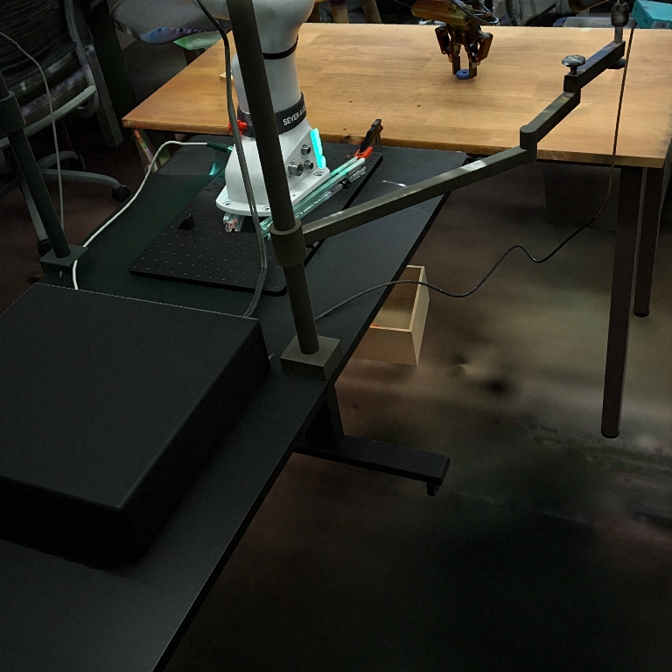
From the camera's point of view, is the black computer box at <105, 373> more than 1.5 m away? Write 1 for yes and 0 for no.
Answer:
0
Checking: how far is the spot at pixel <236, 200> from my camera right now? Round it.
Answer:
About 1.5 m
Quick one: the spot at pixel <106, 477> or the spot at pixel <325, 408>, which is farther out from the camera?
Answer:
The spot at pixel <325, 408>
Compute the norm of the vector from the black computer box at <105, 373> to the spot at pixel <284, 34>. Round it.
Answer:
About 0.6 m
